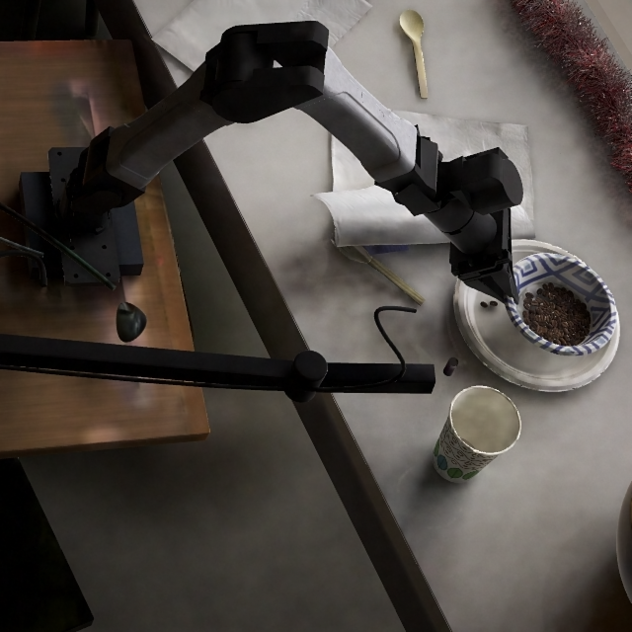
Question: In three-dimensional space, how far apart are the pale yellow spoon seen at <412, 27> and the utensil seen at <362, 254>, in metres? Number only.
Answer: 0.40

Question: Can you tell if the pale yellow spoon seen at <412, 27> is more than 4 m away from the camera?
Answer: No

Question: Quick check: how far is the white patterned paper cup seen at <465, 429> from pixel <562, 593>, in metres? Number only.
Answer: 0.23

